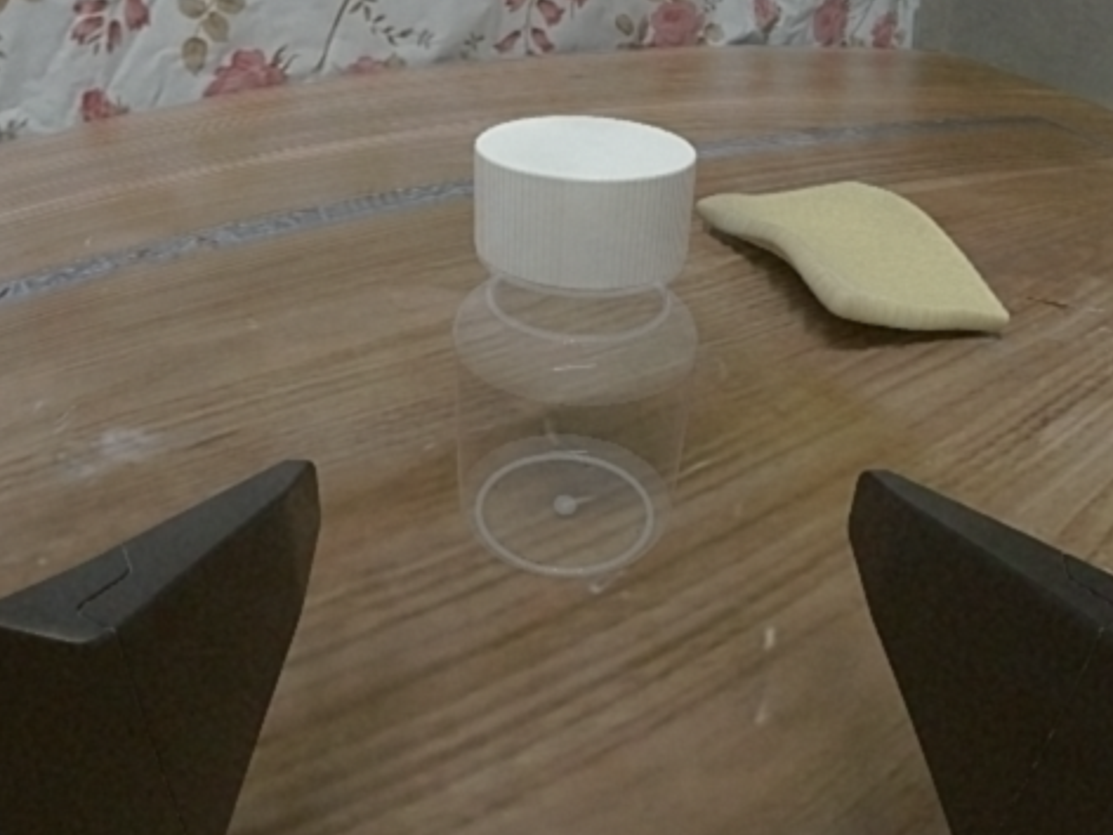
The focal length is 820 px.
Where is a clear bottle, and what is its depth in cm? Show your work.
Position in the image: (576, 449)
Endpoints: (455, 410), (685, 423)
Size in the image = √((685 − 455)² + (423 − 410)²) = 230 px
Actual size ≈ 4.2 cm
Distance from the camera = focal length × actual size ÷ size in the image = 820 × 4.2 ÷ 230 = 15.0 cm
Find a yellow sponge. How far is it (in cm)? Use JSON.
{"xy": [930, 288], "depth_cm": 24.8}
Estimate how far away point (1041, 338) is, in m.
0.24
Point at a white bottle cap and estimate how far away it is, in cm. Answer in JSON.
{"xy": [602, 182], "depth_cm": 11.7}
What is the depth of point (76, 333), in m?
0.24
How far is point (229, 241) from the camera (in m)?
0.30
